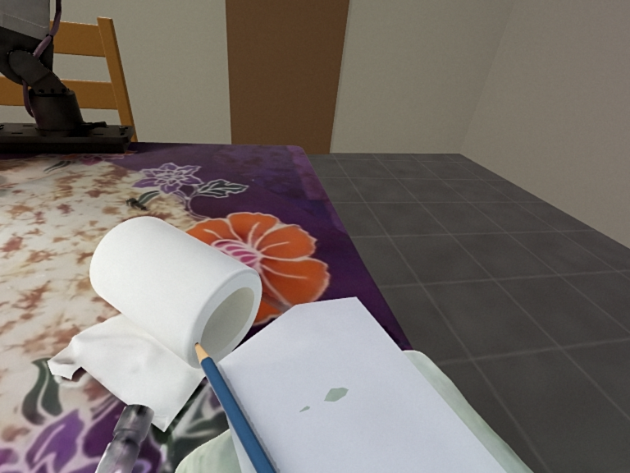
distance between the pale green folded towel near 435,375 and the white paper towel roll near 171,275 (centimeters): 18
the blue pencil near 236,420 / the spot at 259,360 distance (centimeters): 4
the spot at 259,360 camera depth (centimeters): 20
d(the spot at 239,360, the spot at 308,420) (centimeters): 6
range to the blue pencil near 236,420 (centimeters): 16
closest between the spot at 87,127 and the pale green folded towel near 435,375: pale green folded towel near 435,375
